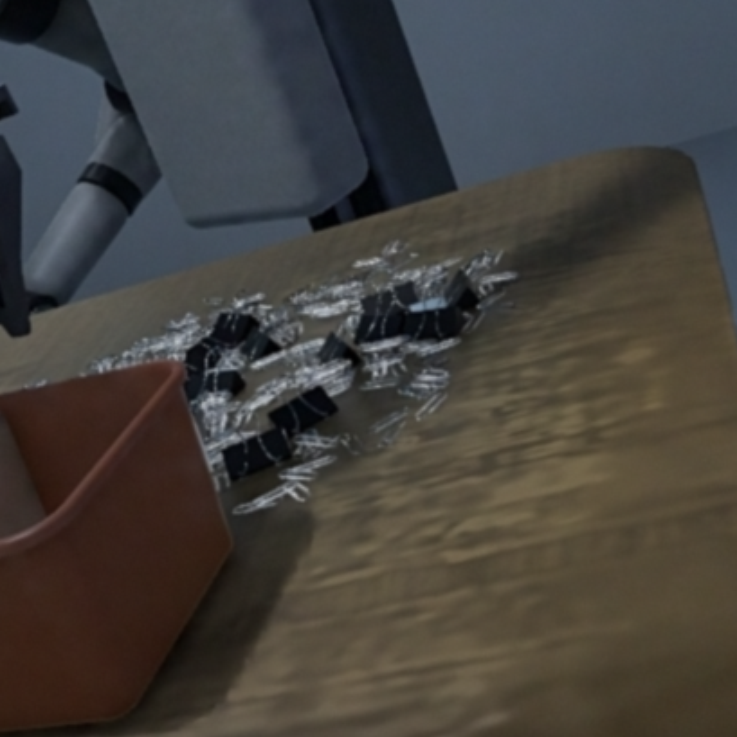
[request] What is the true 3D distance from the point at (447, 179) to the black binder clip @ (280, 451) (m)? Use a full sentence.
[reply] A string stretched from the point at (447, 179) to the black binder clip @ (280, 451) would measure 0.646 meters.
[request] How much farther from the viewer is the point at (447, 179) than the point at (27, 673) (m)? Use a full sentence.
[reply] Measured from the camera, the point at (447, 179) sits behind the point at (27, 673) by 0.751 meters.
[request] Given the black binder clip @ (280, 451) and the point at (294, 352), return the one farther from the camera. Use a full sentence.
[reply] Ranking the black binder clip @ (280, 451) and the point at (294, 352) by depth, the farther comes out as the point at (294, 352).
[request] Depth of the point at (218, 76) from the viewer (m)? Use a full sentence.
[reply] Relative to the camera, the point at (218, 76) sits at a depth of 1.053 meters.
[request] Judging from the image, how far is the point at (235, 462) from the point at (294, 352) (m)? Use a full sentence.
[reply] The straight-line distance between the point at (235, 462) and the point at (294, 352) is 0.127 meters.
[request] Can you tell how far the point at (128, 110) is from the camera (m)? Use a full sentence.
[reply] The camera's distance to the point at (128, 110) comes out to 1.352 meters.
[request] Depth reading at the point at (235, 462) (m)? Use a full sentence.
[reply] The point at (235, 462) is at a depth of 0.662 meters.
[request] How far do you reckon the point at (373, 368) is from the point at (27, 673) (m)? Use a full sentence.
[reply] The real-world distance between the point at (373, 368) and the point at (27, 673) is approximately 0.266 meters.
